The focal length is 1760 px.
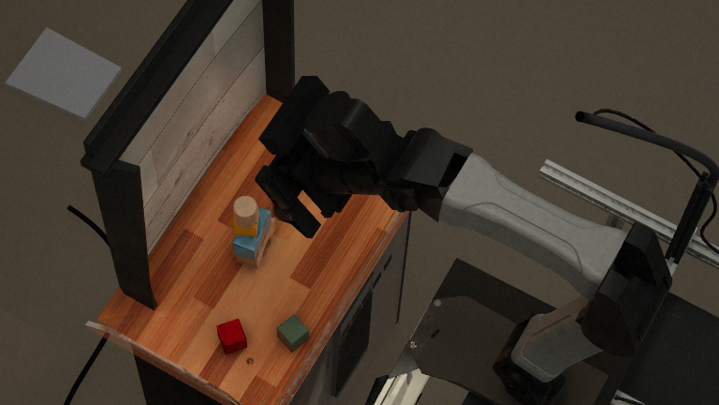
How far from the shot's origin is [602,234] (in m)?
1.763

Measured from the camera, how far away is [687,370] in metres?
2.249

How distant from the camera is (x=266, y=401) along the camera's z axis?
214.6 cm

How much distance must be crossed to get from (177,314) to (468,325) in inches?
14.25

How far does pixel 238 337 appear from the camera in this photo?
215.0cm

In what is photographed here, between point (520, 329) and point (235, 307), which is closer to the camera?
point (520, 329)

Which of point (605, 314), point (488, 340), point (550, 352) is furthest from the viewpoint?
point (488, 340)

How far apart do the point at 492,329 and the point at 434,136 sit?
43.6 centimetres

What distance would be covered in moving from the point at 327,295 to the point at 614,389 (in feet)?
1.226

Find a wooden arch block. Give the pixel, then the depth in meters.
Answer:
[259, 253], 2.202 meters

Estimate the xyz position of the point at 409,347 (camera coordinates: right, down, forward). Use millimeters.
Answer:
(61, 177, 2155)

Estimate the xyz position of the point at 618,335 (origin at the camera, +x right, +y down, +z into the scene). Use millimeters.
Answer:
(263, 134, 1789)

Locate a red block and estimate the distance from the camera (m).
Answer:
[234, 338], 2.149 m

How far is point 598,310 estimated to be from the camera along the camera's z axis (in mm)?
1766

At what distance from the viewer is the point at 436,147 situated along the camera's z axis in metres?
1.800

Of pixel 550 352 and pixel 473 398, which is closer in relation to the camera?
pixel 550 352

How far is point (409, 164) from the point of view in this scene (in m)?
1.788

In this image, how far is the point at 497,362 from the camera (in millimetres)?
2047

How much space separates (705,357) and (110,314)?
0.759 metres

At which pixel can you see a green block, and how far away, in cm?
(288,329), 215.7 cm

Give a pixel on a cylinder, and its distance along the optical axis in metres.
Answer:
(247,206), 2.129 metres
